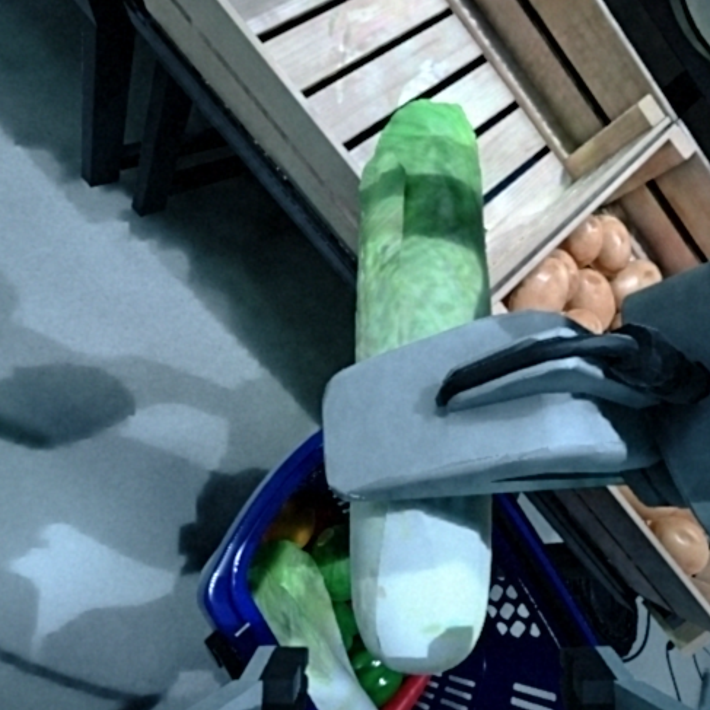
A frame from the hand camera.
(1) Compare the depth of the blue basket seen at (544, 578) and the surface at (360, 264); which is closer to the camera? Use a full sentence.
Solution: Of the blue basket seen at (544, 578) and the surface at (360, 264), the lower depth value goes to the surface at (360, 264).
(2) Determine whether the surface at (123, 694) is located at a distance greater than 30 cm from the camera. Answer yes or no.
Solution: yes
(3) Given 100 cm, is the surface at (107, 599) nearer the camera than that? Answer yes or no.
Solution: yes
